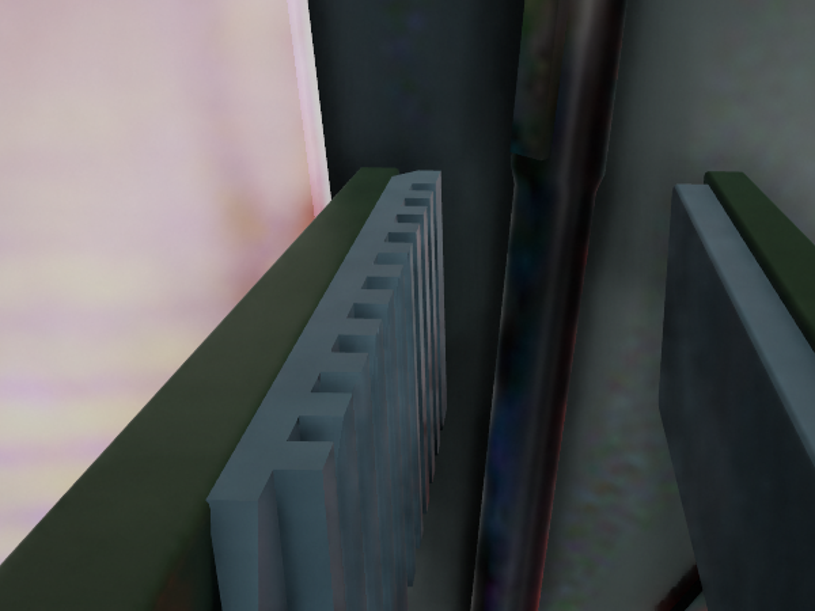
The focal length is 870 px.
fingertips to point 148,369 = 4.3 cm.
